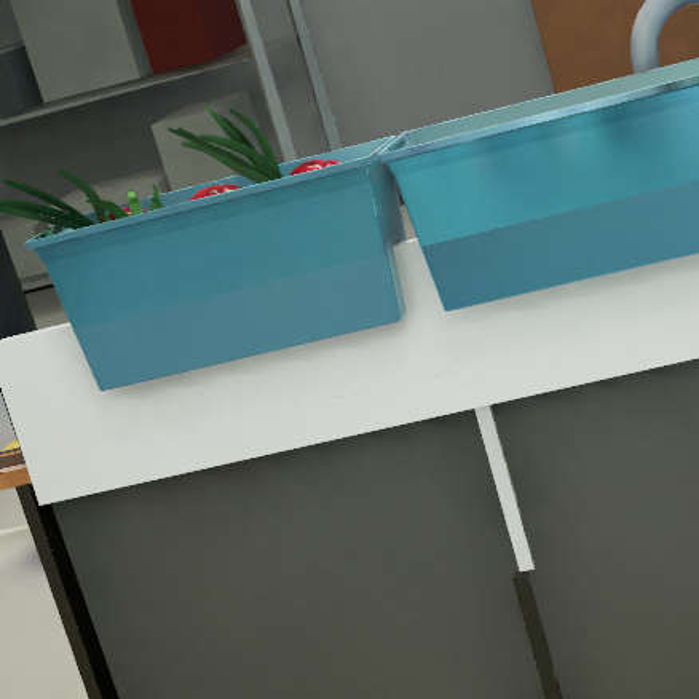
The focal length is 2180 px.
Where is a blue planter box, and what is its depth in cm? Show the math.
Pixel: (627, 163)
Opposite edges: (568, 107), (615, 272)
Apparent size = sqrt((615 - 568)^2 + (272 - 107)^2) = 172 px
True size ≈ 11.9 cm
Depth = focal length * true size / apparent size = 2180 * 11.9 / 172 = 150.8 cm
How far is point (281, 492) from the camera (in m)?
1.633
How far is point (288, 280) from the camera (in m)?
1.530
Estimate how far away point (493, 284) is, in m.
1.515
